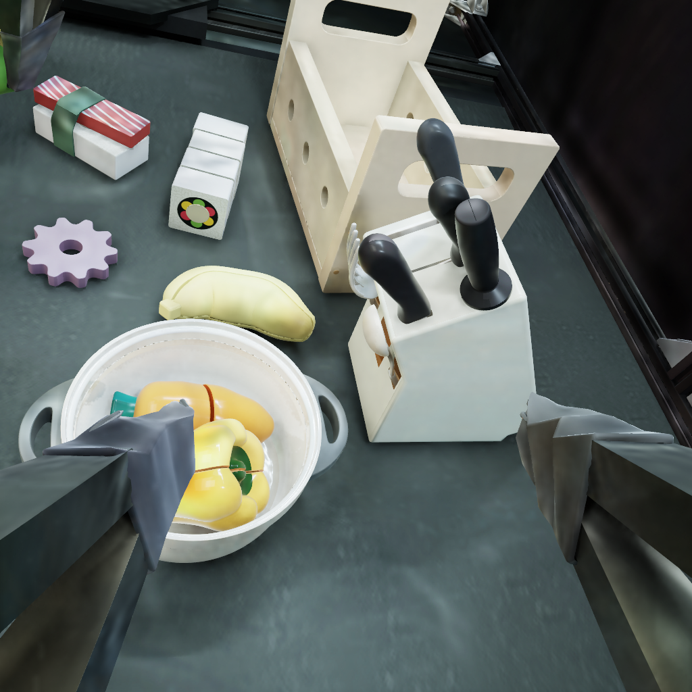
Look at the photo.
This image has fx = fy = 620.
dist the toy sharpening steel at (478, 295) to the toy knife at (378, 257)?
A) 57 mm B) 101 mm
A

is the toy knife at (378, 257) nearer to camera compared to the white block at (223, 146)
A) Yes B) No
A

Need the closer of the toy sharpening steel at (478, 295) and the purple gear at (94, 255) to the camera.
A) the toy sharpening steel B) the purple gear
A

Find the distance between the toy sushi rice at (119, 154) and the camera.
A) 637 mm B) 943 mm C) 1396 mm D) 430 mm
D

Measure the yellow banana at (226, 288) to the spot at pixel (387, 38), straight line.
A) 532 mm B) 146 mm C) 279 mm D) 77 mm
C

